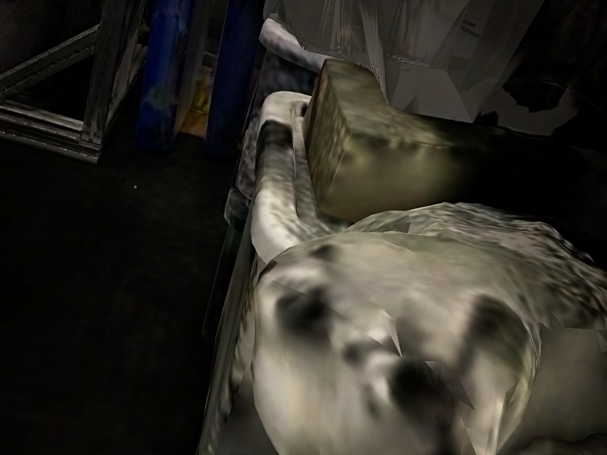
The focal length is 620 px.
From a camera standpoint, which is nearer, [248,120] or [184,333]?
[184,333]

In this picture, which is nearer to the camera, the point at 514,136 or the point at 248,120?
the point at 514,136

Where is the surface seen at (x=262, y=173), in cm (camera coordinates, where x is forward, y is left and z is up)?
(45.2, 3.0, 3.9)

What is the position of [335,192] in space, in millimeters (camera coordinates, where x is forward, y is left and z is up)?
(426, -22, 24)

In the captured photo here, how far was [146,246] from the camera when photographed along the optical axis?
116.3 centimetres

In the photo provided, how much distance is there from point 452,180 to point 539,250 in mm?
124

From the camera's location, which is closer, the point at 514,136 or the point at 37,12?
the point at 514,136

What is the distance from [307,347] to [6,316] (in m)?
0.820

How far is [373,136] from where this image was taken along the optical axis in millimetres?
401

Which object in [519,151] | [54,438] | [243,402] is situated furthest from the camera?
[54,438]

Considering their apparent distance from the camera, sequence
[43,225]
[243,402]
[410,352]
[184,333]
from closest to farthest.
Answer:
[410,352], [243,402], [184,333], [43,225]

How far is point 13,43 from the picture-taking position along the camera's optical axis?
122.2 centimetres

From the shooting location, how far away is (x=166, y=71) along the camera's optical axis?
1.326m

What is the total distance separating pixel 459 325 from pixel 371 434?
0.049m

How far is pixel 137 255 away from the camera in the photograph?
3.721 feet

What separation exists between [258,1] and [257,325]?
1131mm

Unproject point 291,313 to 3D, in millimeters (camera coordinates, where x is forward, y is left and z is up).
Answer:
(238, 5, -33)

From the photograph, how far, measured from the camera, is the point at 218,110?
4.650 feet

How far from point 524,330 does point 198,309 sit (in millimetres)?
905

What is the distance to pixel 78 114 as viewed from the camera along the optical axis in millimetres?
1445

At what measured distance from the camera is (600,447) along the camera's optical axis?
260mm

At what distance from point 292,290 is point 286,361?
0.030 meters

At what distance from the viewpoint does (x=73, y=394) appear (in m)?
0.860
